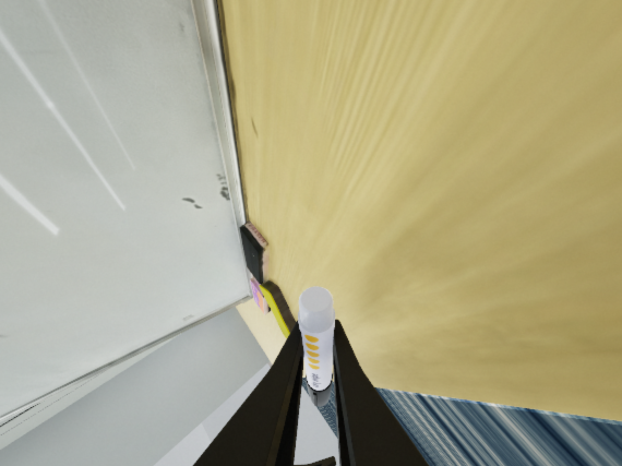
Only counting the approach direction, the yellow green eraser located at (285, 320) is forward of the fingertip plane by 0.187 metres.
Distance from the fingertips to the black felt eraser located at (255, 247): 0.211 metres.
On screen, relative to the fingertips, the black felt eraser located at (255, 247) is higher.
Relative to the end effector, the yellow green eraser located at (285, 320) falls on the left.
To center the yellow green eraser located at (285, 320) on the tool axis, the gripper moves 0.069 metres left and 0.224 metres down.
